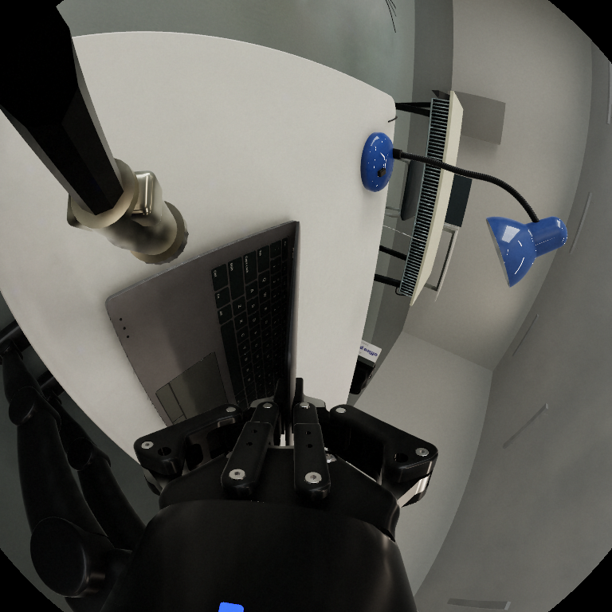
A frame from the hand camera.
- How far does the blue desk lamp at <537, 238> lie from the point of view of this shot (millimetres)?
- Roughly 278 mm.
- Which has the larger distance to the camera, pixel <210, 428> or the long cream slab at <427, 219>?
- The long cream slab at <427, 219>.
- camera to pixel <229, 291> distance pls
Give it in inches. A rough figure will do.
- Roughly 10 in.
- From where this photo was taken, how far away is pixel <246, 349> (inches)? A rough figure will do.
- Roughly 12 in.
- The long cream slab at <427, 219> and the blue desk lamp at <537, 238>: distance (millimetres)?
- Roughly 1048 mm.
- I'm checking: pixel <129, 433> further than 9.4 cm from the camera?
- Yes.
